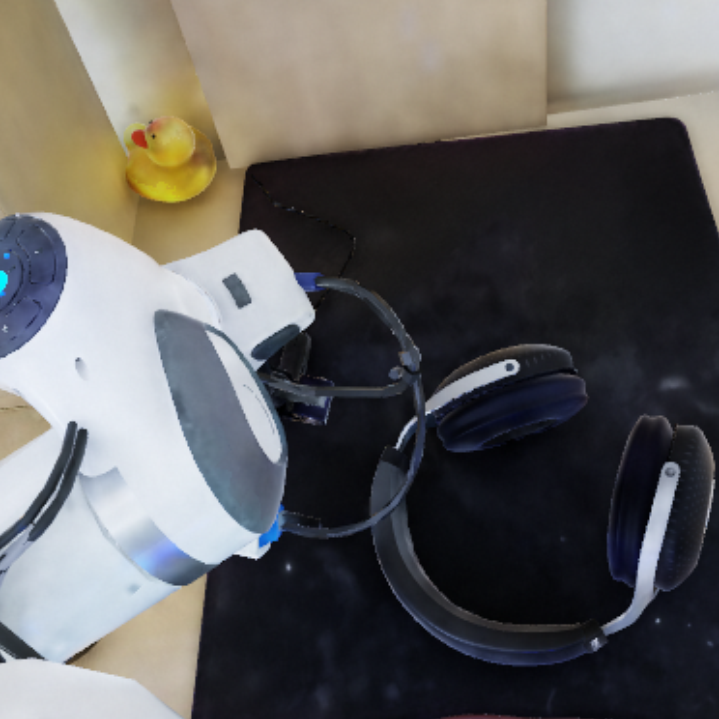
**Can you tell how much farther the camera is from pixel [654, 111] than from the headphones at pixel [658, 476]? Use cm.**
around 29.2 centimeters

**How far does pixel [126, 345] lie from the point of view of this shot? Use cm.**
around 41.5 centimeters

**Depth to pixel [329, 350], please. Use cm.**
around 76.0 centimeters

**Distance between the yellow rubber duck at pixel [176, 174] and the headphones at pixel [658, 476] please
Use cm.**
around 50.4 centimeters

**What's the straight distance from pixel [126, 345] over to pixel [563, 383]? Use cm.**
around 32.5 centimeters

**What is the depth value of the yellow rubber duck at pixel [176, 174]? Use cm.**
around 86.0 centimeters

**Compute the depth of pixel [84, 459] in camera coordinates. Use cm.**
around 40.8 centimeters

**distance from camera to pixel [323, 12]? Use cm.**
around 77.0 centimeters

